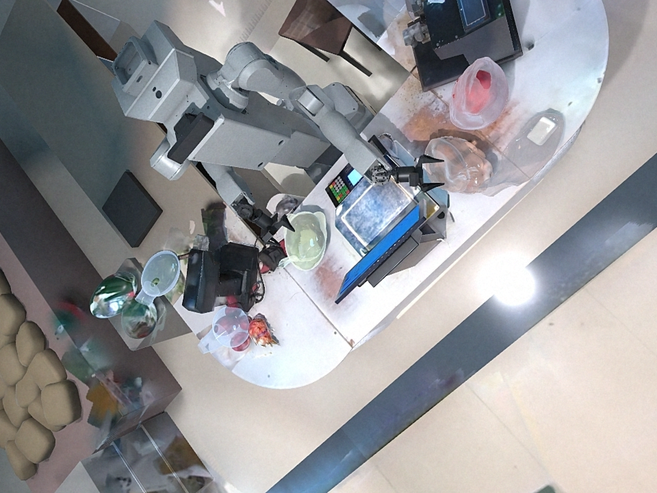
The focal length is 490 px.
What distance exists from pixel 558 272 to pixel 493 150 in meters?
0.989

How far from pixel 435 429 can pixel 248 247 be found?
1.541m

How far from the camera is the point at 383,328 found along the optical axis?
2.824 m

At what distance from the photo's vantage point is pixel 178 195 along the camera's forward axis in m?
2.544

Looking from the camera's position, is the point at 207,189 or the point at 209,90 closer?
the point at 209,90

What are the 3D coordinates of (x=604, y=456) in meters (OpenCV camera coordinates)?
(1.374, 1.047, 2.512)

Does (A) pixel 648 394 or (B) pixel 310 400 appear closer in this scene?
(A) pixel 648 394

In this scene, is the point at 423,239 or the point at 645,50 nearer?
the point at 423,239

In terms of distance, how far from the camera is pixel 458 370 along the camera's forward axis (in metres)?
2.786

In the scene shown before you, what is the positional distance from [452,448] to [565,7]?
225.6 centimetres

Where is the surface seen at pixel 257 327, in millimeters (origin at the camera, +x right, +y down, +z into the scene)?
(-335, 381, 2291)

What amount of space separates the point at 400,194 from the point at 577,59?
759 mm

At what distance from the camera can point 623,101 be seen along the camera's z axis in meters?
2.391

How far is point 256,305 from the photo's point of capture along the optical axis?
2376 mm

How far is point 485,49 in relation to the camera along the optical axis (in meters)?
1.688

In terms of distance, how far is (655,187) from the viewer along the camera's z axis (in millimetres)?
2359

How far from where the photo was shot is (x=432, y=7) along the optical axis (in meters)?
1.573
